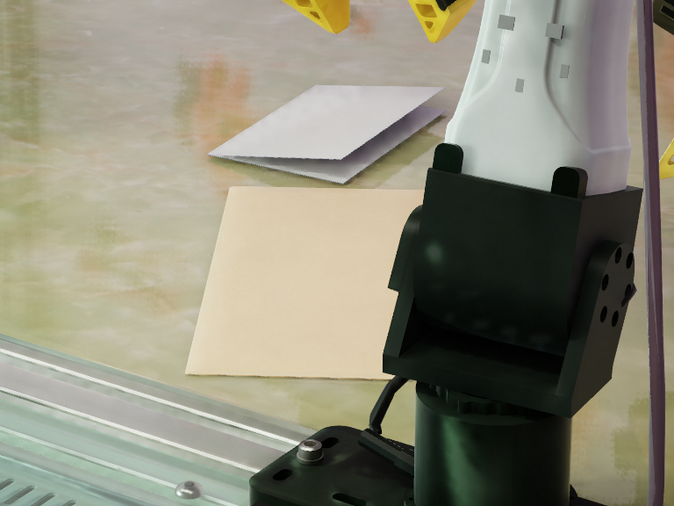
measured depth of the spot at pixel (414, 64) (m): 1.6
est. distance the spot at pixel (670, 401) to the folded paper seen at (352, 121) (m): 0.3
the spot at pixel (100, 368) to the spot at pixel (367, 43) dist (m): 0.5
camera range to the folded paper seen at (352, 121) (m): 1.5
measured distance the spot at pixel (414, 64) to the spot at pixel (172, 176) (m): 0.2
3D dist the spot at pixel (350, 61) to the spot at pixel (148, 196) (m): 0.2
